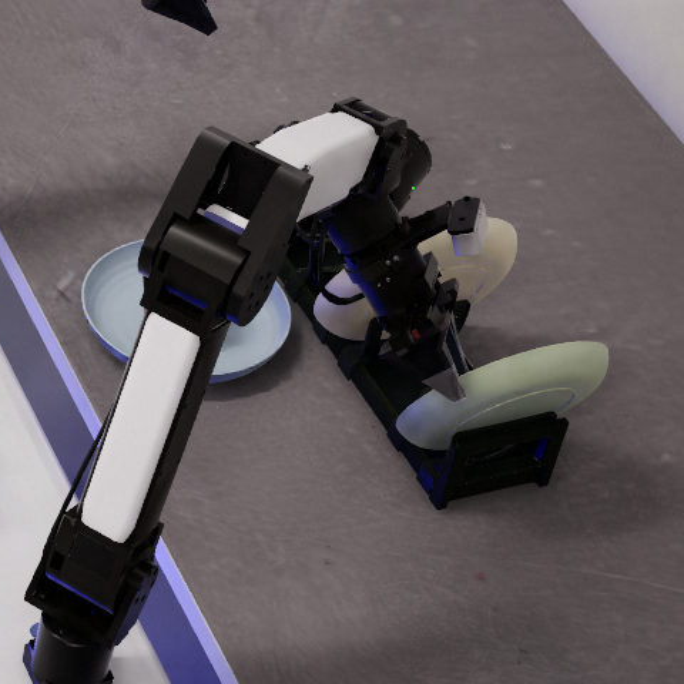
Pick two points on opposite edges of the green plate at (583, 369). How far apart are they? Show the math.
True size ≈ 18.8 cm
Edges: (396, 428), (608, 361)
Size in pixels = √((608 - 396)² + (428 - 361)²) = 222 px
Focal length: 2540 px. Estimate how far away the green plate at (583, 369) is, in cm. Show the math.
Distance from the camera = focal length · true size / size in pixels = 2540 · 18.8 / 222 = 215.1 cm
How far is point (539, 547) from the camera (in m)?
2.195
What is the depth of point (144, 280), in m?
1.850
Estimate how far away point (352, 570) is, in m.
2.143
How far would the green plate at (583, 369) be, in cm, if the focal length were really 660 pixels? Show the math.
Distance from the camera = focal length · true size / size in pixels = 660 · 18.8 / 222 = 55.9 cm
